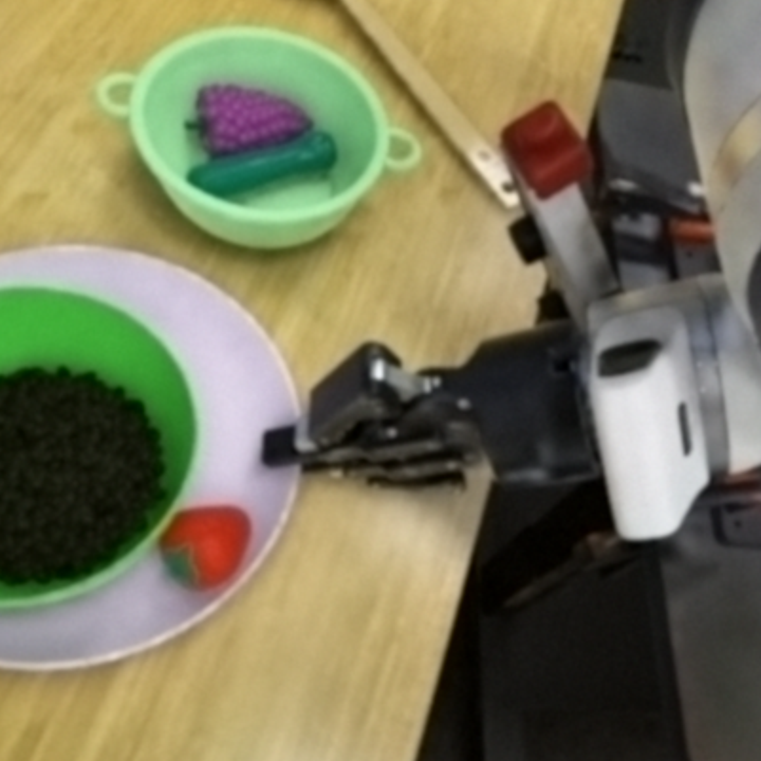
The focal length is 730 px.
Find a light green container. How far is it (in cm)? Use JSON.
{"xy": [315, 213], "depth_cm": 42.9}
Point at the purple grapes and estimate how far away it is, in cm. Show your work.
Pixel: (234, 112)
Opposite edges: (184, 128), (296, 104)
Span in pixels = √((296 − 184)² + (128 − 104)²) = 115 px
Real span ≈ 8.0 cm
Depth = focal length × real span ÷ span in pixels = 730 × 8.0 ÷ 115 = 50.8 cm
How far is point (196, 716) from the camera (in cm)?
36.9
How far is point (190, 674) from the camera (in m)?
0.376
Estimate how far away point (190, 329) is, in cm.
44.3
